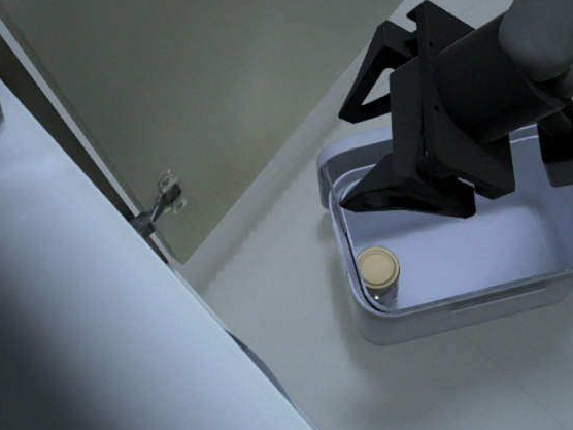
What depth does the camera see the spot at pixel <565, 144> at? 16.0 inches
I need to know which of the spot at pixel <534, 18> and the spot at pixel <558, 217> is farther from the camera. the spot at pixel <558, 217>
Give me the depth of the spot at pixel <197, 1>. 19.4 inches
